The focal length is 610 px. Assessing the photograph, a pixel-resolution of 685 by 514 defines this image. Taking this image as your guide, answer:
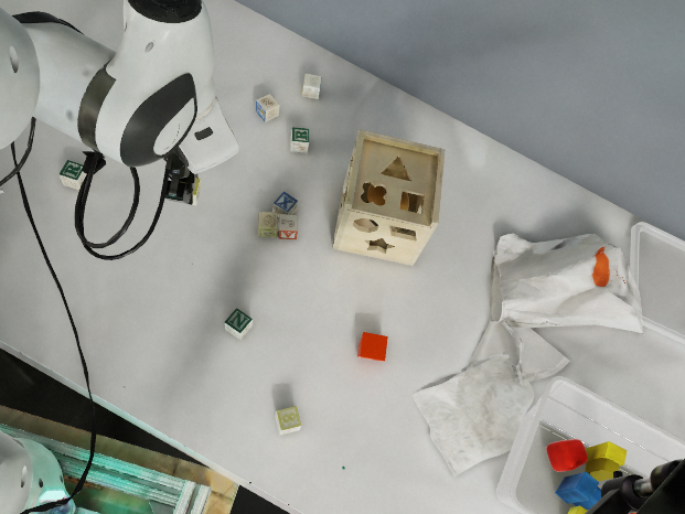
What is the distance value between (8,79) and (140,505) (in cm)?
68.8

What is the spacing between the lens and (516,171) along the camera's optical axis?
3.786 feet

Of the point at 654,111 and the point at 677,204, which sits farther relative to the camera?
the point at 677,204

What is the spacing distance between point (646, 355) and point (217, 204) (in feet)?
2.532

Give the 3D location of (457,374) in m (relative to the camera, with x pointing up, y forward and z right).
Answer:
(-0.188, 0.950, 0.183)

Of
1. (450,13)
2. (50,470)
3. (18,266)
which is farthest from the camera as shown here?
(450,13)

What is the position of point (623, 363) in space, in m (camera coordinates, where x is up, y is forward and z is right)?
(-0.181, 1.006, 0.476)

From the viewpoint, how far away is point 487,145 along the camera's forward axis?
117.1cm

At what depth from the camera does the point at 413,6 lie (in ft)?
3.412

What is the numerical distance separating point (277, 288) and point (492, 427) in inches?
15.70

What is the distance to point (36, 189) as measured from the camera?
0.981m

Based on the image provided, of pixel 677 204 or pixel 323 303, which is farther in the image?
pixel 677 204

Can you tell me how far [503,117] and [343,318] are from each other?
0.488 m

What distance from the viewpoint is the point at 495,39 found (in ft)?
3.316

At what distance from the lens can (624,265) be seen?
3.366 feet

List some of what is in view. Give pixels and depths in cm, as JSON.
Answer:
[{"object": "blue brick", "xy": [585, 488], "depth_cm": 83.1}, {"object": "crumpled white sheet", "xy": [459, 418], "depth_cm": 91.2}, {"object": "crumpled white bag", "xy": [546, 277], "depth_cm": 98.5}, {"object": "wooden shape sorter cube", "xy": [424, 183], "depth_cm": 94.5}]

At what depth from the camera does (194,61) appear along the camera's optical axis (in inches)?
24.67

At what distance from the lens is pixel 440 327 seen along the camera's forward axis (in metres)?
0.983
